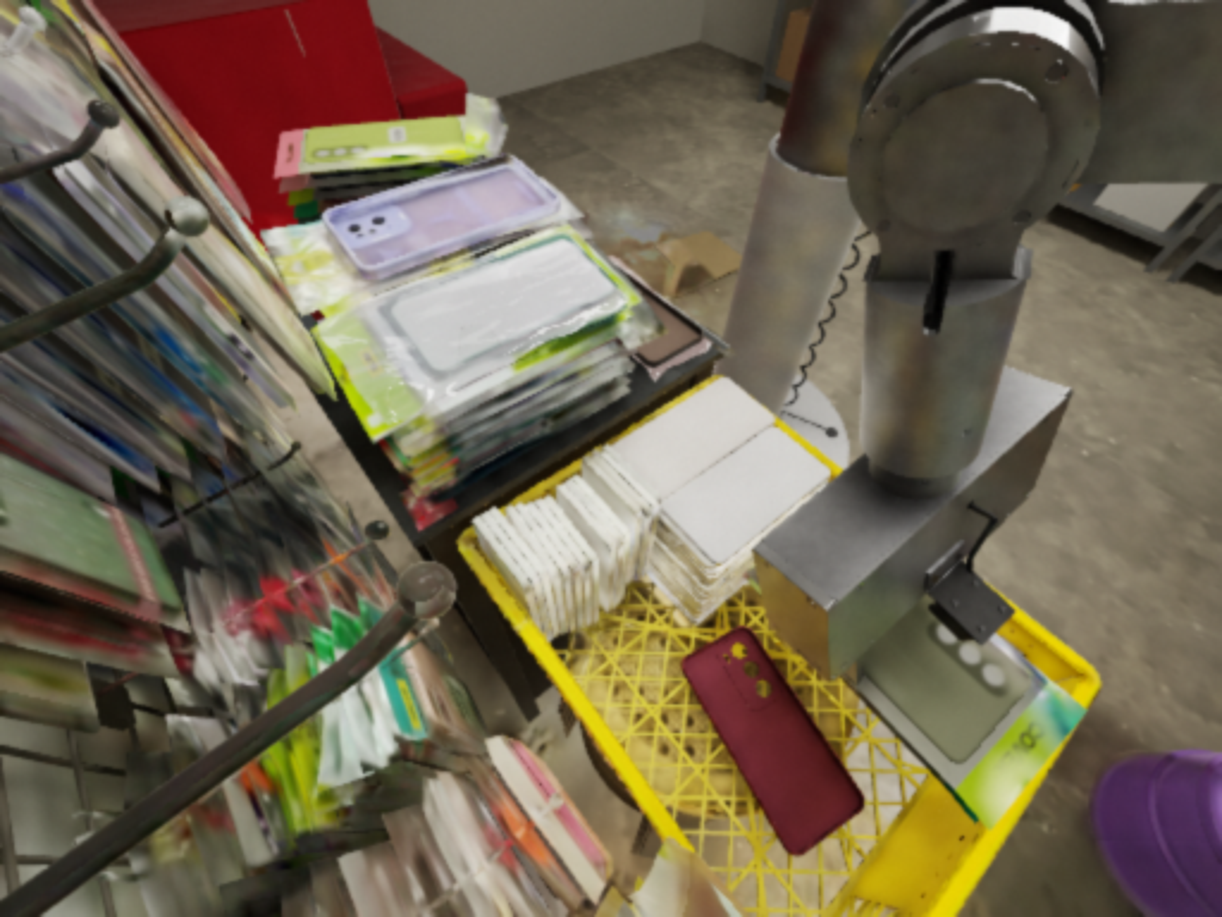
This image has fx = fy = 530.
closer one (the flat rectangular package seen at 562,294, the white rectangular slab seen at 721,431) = flat rectangular package
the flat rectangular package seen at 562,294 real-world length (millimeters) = 199
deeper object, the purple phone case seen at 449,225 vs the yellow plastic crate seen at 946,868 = purple phone case
